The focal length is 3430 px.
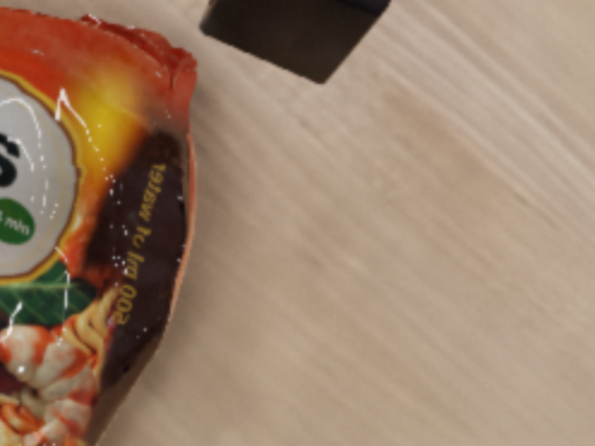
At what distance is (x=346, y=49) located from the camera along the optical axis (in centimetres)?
63.1

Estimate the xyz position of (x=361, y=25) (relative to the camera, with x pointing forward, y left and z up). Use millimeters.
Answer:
(616, -11, 35)

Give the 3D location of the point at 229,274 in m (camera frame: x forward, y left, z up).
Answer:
(0.816, 0.016, -0.012)

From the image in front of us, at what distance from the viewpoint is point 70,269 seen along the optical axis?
0.777m

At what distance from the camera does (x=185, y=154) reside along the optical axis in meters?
0.790

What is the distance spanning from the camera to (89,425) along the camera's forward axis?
2.491 feet

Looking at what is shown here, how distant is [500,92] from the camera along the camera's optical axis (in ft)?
2.744

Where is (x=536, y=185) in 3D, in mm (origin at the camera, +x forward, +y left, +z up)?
(828, -58, 9)

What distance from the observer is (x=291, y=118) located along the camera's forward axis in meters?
0.831

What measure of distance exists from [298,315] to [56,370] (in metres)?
0.072

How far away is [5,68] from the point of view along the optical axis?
783 millimetres

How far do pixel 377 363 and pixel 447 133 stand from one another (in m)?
0.062

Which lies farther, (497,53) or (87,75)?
(497,53)

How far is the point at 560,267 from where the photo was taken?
0.821 metres

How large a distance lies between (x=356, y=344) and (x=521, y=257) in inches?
1.80

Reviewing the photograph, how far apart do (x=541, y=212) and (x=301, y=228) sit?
0.058 m

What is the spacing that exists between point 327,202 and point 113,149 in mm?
68

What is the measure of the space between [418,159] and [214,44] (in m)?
0.057

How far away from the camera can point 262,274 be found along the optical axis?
0.816 meters
